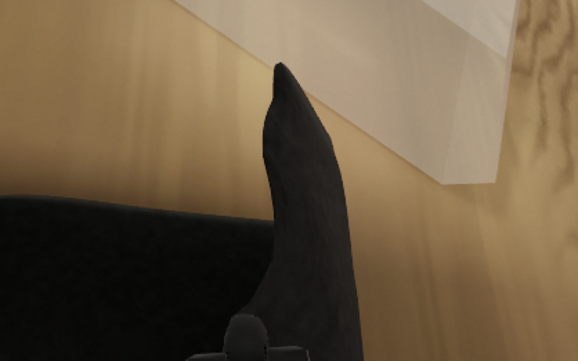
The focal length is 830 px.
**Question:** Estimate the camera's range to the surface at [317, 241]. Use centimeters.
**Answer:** 22.6 cm

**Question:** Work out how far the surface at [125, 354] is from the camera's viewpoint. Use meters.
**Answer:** 0.280 m

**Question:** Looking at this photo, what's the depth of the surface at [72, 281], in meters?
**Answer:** 0.285 m

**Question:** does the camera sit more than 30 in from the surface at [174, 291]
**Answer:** no

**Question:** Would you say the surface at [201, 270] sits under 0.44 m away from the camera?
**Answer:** yes

